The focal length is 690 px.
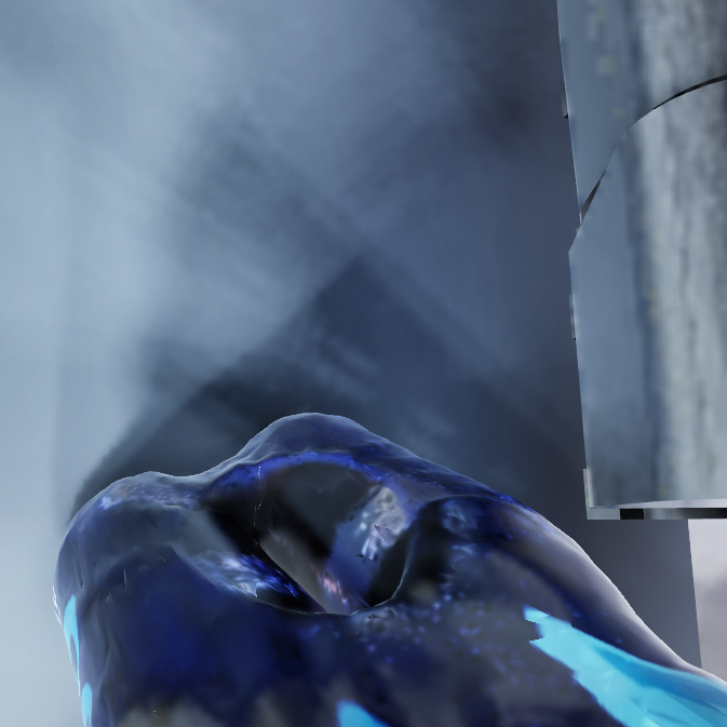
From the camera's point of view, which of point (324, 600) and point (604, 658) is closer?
point (604, 658)

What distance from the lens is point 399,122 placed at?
9.33 inches

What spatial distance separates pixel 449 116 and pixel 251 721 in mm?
207

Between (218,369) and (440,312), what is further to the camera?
(440,312)

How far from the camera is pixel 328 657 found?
12.0cm

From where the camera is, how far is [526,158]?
26.9 cm

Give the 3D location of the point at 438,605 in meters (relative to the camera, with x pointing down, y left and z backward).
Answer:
(0.045, -0.014, -0.130)

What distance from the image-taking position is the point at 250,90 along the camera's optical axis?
208 mm

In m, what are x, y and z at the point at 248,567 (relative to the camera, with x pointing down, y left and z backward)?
(0.044, 0.025, -0.148)

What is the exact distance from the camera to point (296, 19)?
21.2 cm

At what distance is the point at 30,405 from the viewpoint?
0.631 feet

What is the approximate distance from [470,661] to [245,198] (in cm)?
15.0

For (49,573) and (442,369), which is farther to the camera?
(442,369)

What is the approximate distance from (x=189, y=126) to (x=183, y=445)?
3.83 inches

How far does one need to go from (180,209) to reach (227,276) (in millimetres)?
25

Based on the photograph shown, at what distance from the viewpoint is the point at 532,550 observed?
13.7cm

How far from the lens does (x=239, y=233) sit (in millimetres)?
215

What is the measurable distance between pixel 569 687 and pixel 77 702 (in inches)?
6.53

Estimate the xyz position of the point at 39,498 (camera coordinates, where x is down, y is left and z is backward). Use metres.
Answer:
(0.039, 0.093, -0.198)

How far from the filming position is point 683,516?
6.1cm

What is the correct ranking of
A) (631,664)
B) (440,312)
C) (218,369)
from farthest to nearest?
(440,312)
(218,369)
(631,664)

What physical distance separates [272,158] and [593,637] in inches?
6.40

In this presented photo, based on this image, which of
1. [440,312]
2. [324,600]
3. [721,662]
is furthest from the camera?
[721,662]
